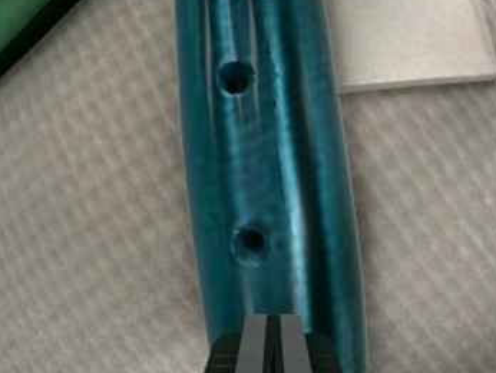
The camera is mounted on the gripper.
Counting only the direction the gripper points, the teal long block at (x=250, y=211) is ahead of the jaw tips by 36 millimeters.
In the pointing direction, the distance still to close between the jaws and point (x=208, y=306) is 38 millimeters.
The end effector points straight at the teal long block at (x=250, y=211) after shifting 7 millimeters to the left and 31 millimeters up.
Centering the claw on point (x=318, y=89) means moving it 15 millimeters to the right and 70 millimeters up.
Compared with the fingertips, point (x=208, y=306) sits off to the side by 22 millimeters to the left.
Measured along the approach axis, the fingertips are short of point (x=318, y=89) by 44 millimeters.
